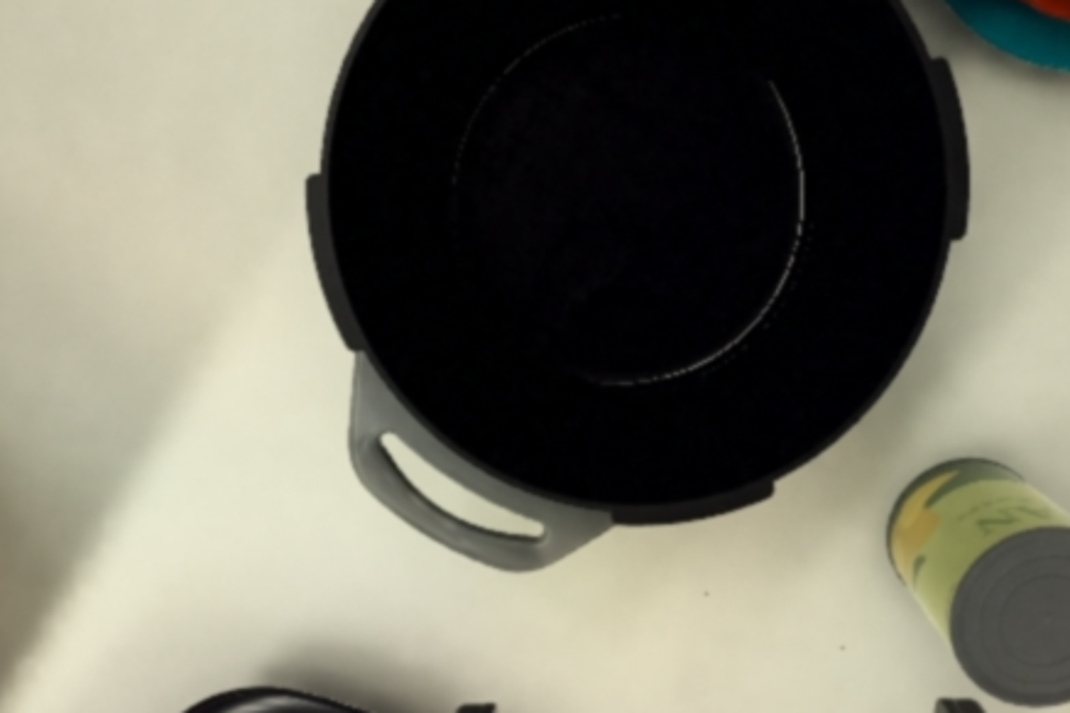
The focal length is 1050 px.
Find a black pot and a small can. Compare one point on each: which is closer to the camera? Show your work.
Black pot: pixel (603, 253), depth ≈ 26.9 cm
Small can: pixel (1022, 552), depth ≈ 23.4 cm
Compare the depths: 23.4 < 26.9
Closer: small can
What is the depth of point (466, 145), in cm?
26.2
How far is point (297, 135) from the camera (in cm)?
26.6
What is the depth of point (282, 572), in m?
0.297
